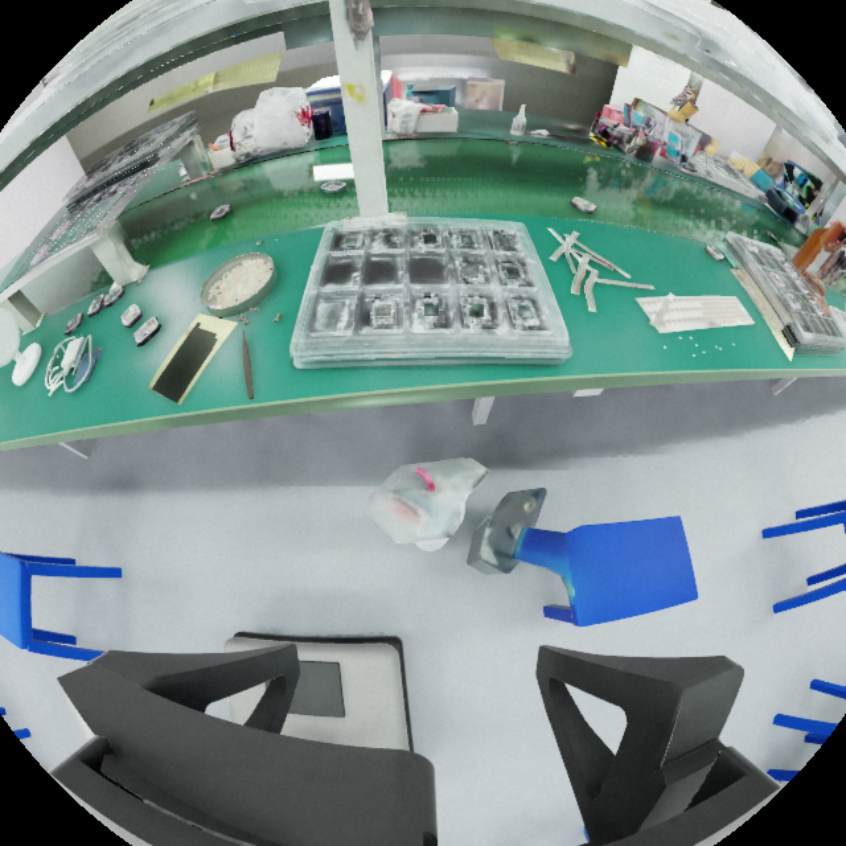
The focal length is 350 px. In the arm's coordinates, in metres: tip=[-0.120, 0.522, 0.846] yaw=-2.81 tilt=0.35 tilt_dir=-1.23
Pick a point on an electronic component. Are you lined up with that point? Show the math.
Electronic component: at (524, 319)
Where the gripper would land: (423, 591)
Offset right in the picture ≈ 0.109 m
Offset up in the picture ≈ 0.288 m
Picture right, in the arm's axes = (cos(yaw), sin(yaw)) = (cos(-2.81), sin(-2.81)) = (-0.946, -0.326)
Picture up, in the arm's axes = (-sin(yaw), cos(yaw)) = (0.326, -0.946)
Move = offset right × picture right + offset up × picture up = 0.109 × (-0.946, -0.326) + 0.288 × (0.326, -0.946) = (-0.009, -0.308) m
Target = tip + move = (-0.120, 0.522) + (-0.009, -0.308) = (-0.129, 0.214) m
Distance to move = √((-0.009)² + (-0.308)²) = 0.308 m
Lined up (within 0.02 m)? 0.308 ≥ 0.02, so no
